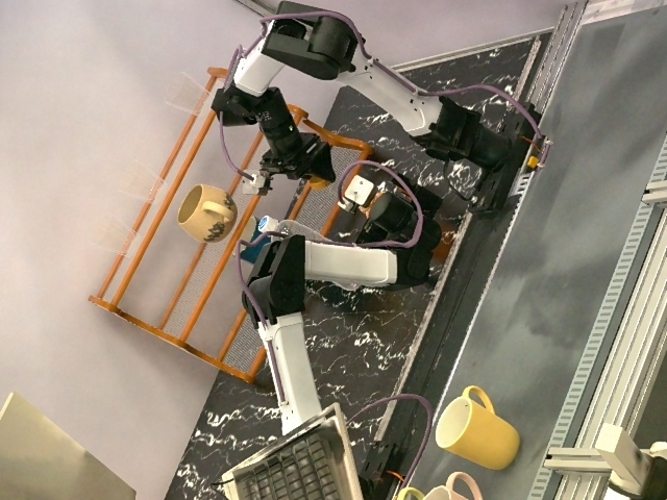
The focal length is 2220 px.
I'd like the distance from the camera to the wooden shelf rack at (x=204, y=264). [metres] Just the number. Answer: 4.15
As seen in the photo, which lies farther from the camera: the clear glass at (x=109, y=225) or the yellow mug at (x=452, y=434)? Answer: clear glass
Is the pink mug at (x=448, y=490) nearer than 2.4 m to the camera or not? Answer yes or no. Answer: No
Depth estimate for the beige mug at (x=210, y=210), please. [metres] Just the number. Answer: 4.07
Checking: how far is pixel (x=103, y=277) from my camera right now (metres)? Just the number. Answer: 4.16
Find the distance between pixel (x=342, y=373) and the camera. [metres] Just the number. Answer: 3.82
